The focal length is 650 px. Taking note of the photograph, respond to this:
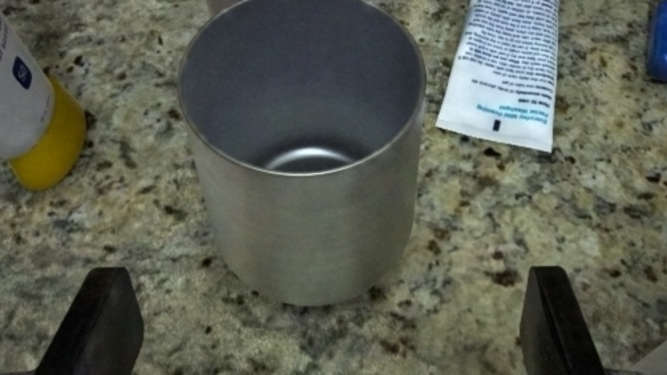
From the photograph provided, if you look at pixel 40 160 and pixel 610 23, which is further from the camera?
pixel 610 23

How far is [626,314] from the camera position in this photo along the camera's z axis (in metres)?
0.28

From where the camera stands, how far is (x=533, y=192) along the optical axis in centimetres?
31.2

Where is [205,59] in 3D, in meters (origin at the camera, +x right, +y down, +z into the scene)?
(-0.044, -0.044, 0.227)

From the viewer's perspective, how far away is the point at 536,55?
34.0 centimetres

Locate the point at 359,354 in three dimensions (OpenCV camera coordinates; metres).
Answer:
(0.011, 0.069, 0.272)

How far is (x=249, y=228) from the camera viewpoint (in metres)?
0.22

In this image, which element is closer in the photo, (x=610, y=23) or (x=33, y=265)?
(x=33, y=265)

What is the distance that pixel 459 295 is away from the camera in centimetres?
28.5

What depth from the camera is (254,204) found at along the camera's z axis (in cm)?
20.5

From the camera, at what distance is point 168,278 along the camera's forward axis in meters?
0.29

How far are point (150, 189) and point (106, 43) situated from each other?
10.1 centimetres

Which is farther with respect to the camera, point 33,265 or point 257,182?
point 33,265

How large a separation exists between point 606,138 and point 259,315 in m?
0.19

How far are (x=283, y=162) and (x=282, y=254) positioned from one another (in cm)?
8.8

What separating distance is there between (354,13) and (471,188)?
118 millimetres

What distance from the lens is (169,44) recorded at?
0.36m

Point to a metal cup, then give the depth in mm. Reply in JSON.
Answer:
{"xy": [335, 117], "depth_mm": 292}
